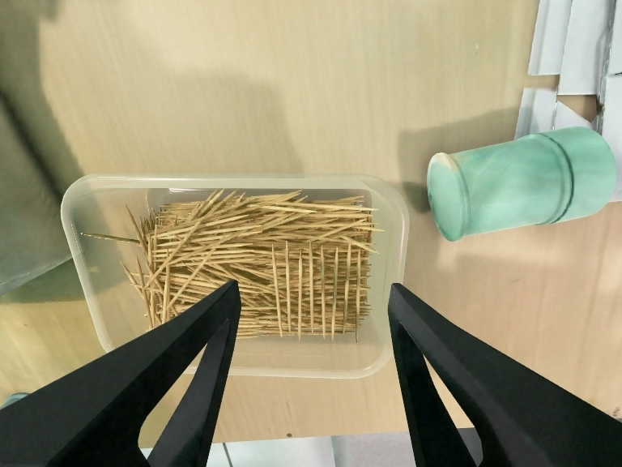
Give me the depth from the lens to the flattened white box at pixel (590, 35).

about 150 mm

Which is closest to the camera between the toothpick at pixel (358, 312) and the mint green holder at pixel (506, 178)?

the mint green holder

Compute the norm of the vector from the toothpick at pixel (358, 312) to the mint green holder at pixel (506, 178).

about 103 mm

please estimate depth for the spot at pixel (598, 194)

about 133 mm

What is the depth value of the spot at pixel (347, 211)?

about 169 mm

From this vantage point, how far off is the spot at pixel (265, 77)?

about 167 mm

